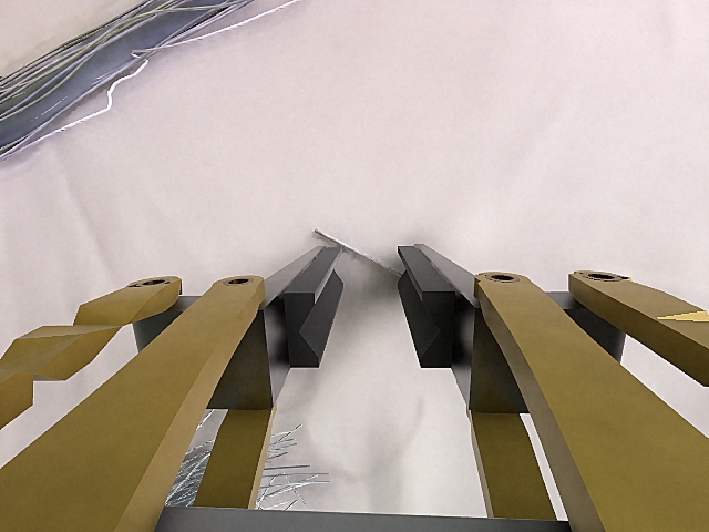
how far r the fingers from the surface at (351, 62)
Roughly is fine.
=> approx. 10 cm
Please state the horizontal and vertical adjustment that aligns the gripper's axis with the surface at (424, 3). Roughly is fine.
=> 3 cm right, then 12 cm up
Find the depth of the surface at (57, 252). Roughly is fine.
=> approx. 15 cm
